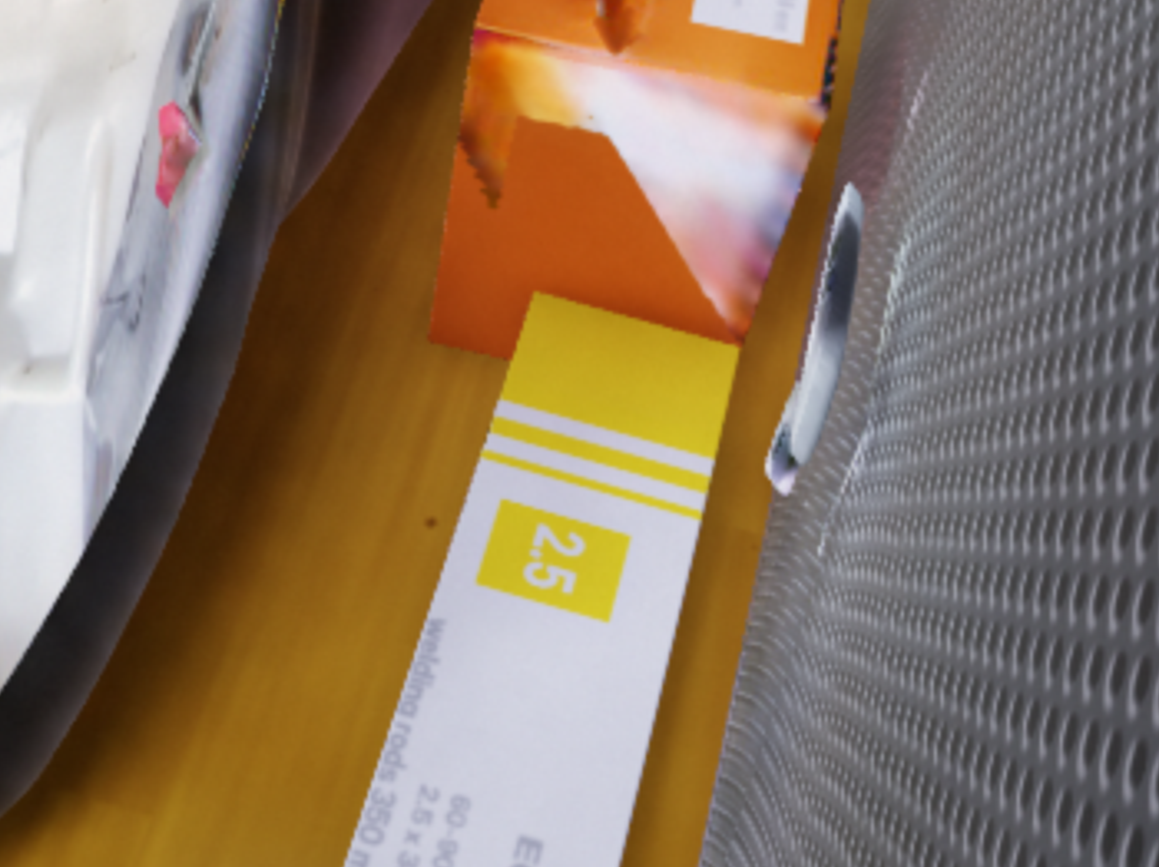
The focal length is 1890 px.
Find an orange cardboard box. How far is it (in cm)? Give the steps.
Location: (687, 186)
Endpoints: (467, 87), (810, 156)
Size in pixels = √((810 − 467)² + (156 − 87)²) = 350 px
Actual size ≈ 9.1 cm
Distance from the camera = focal length × actual size / size in pixels = 1890 × 9.1 / 350 = 49.1 cm
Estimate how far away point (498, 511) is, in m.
0.506
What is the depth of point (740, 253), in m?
0.524
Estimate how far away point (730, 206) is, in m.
0.511
